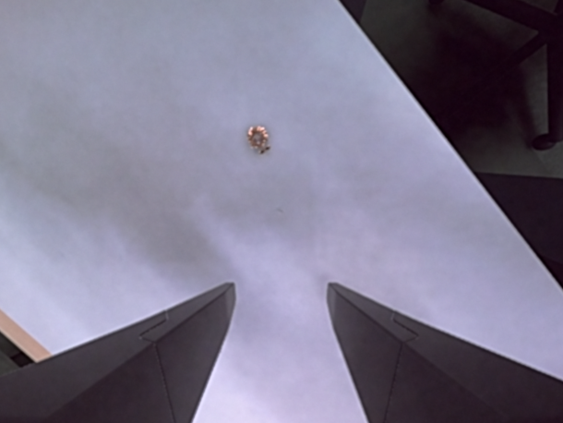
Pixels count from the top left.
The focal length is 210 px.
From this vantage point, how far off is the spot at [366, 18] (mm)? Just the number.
648
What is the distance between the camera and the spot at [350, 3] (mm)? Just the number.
425
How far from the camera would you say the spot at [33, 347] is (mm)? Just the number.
312
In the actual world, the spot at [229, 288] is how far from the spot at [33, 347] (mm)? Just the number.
461
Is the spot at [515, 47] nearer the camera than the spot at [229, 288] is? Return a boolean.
false
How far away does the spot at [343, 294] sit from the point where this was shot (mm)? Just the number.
77
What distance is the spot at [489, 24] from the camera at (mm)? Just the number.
601
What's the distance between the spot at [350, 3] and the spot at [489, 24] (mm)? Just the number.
485
